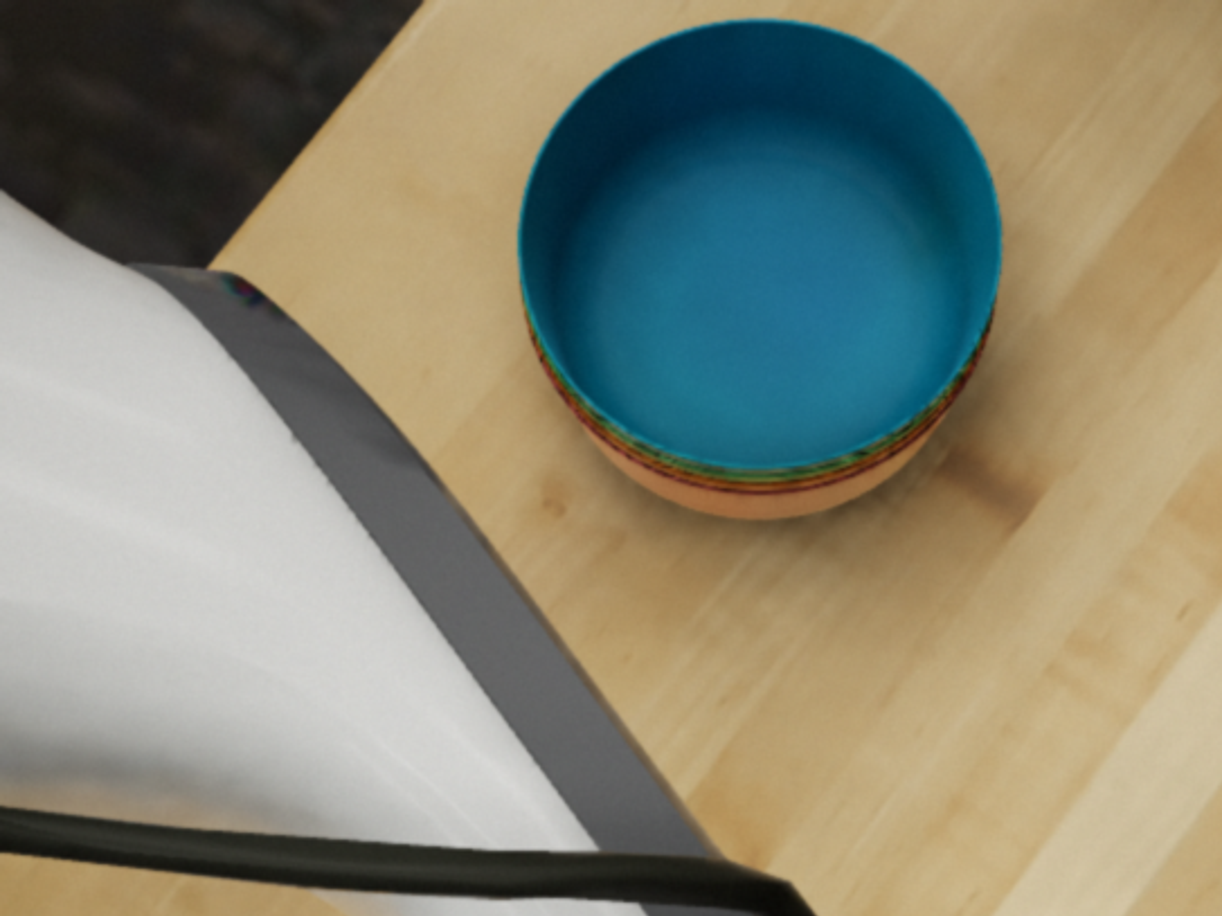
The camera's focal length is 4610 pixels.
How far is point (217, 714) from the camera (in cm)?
52.7
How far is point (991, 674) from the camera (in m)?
1.155
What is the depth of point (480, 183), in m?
1.190
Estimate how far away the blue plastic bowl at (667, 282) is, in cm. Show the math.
Real span ≈ 11.7 cm
Opposite edges: (594, 411), (927, 78)
Span in pixels = sqrt((927 - 594)^2 + (411 - 78)^2) = 471 px
Depth = focal length * real span / span in pixels = 4610 * 11.7 / 471 = 114.5 cm
